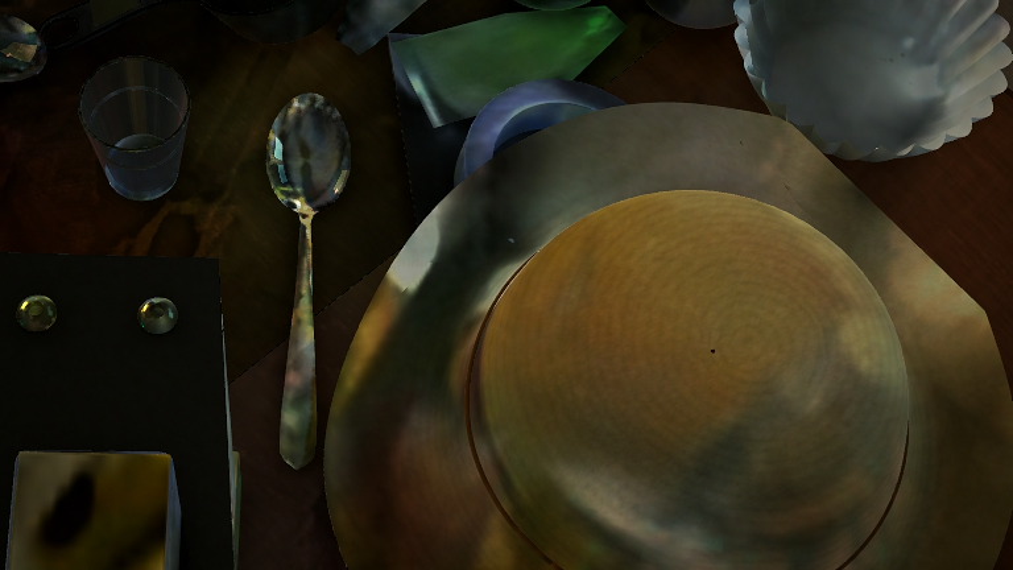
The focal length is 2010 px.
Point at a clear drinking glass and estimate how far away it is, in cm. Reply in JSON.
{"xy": [145, 90], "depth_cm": 97.5}
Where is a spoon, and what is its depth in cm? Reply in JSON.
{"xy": [313, 161], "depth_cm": 101.1}
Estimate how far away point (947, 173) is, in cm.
104.5
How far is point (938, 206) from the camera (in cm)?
103.6
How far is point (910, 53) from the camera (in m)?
1.075
